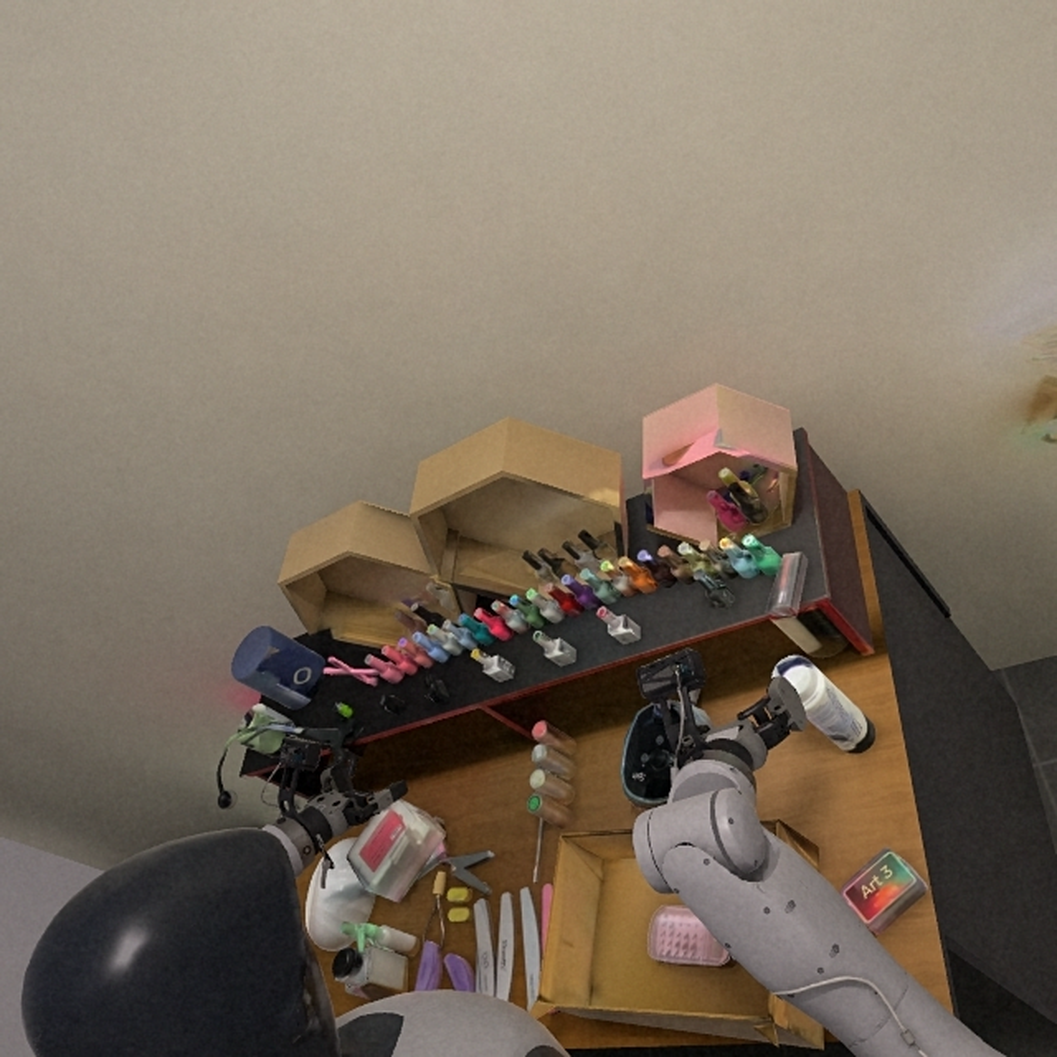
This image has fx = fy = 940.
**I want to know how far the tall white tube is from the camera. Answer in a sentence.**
In this image, the depth of the tall white tube is roughly 3.8 feet.

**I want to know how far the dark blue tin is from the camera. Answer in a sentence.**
In this image, the depth of the dark blue tin is roughly 5.7 feet.

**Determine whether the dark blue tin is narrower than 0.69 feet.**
Yes

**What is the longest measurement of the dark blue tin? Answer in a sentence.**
Measured end to end, the dark blue tin is approximately 0.6 feet.

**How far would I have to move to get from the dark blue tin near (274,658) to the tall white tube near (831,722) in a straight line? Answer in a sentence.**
Taking depth into account, the dark blue tin near (274,658) and the tall white tube near (831,722) are 3.3 feet apart.

